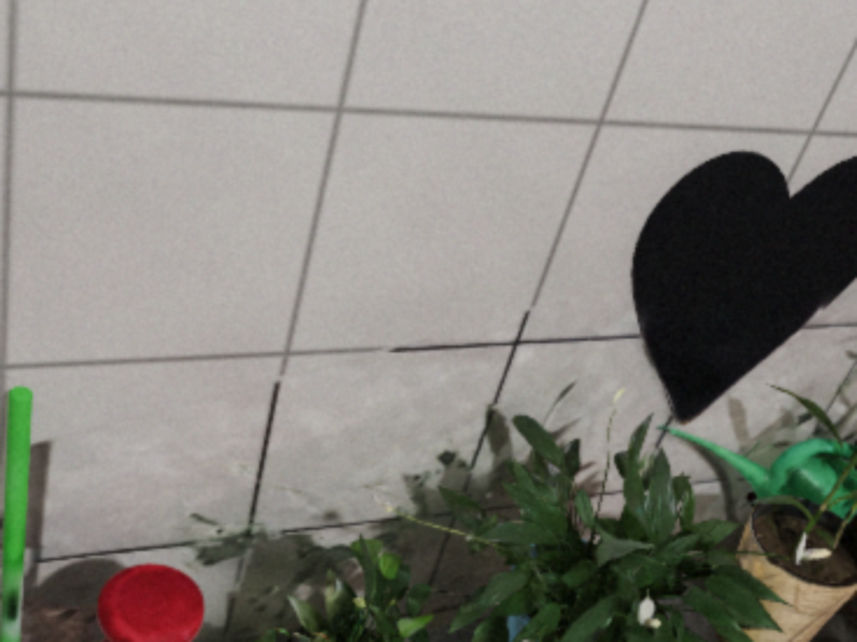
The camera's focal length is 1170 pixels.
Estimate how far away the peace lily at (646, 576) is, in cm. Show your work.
Real size ≈ 37.0 cm
Edges: (469, 549), (781, 598)
Size in the image = √((781 - 469)² + (598 - 549)²) = 316 px
Distance = focal length × real size / size in the image = 1170 × 37.0 / 316 = 137.0 cm
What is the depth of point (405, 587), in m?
1.43
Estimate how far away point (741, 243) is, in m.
1.52
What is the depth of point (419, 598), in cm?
140.7
